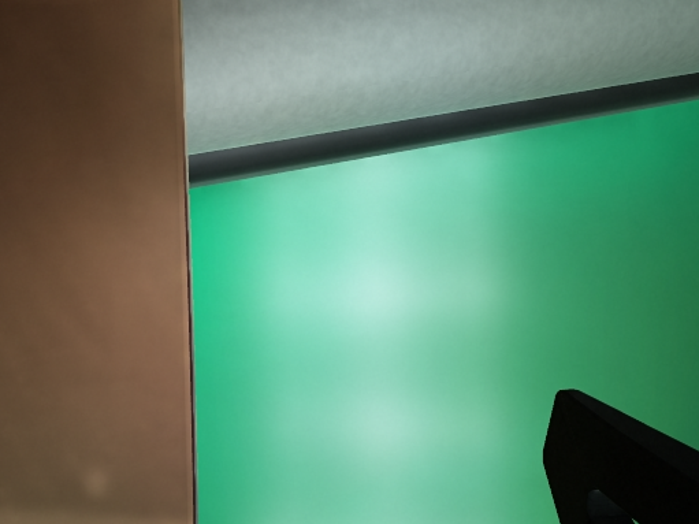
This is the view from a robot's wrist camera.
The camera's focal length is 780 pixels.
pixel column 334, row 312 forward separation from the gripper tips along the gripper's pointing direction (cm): 36.6
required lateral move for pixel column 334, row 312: right
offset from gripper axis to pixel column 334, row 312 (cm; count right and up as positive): [6.6, -22.3]
